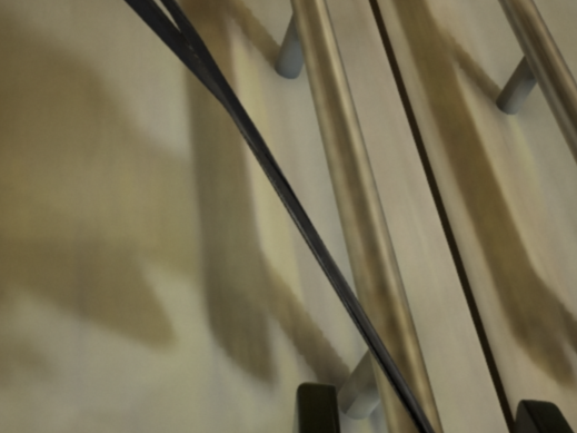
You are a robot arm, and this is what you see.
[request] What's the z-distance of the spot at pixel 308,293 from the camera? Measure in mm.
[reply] 224 mm
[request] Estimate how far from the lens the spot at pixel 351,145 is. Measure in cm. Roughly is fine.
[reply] 22 cm
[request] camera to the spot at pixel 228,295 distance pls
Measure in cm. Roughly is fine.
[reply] 22 cm
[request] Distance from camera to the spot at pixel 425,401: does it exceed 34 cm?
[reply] no
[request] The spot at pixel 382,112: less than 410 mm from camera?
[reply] yes
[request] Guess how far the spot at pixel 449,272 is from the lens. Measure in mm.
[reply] 245 mm
